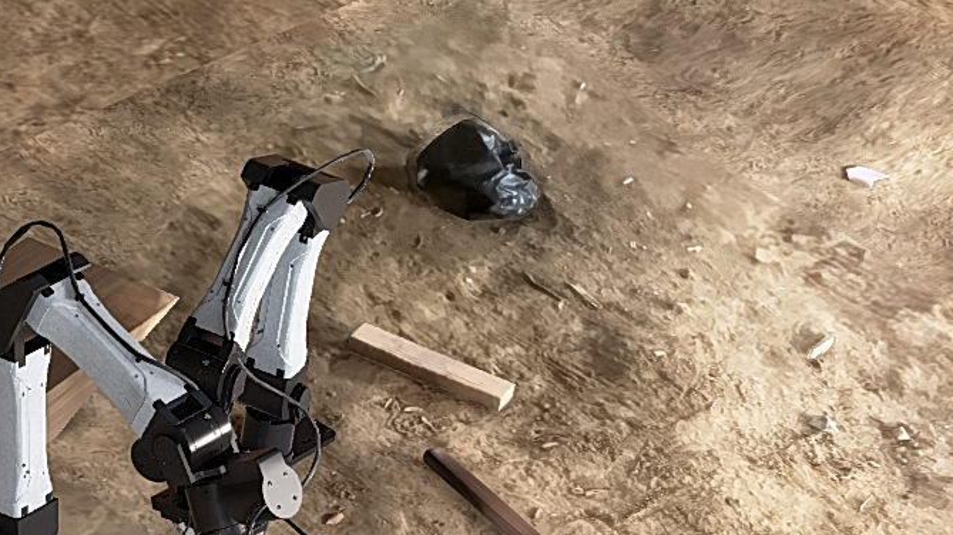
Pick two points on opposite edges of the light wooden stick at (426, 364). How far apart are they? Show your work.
Actual size ≈ 22.0 cm
Opposite edges: (351, 334), (509, 399)
Apparent size = √((509 - 351)² + (399 - 334)²) = 171 px
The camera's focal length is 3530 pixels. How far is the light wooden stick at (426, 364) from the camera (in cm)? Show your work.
Distance = focal length · actual size / apparent size = 3530 · 22.0 / 171 = 454.2 cm
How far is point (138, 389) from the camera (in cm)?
363.5
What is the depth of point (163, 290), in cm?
439.4
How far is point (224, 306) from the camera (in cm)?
391.6
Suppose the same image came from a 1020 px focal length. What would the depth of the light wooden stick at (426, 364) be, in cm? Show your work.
Distance = focal length · actual size / apparent size = 1020 · 22.0 / 171 = 131.2 cm
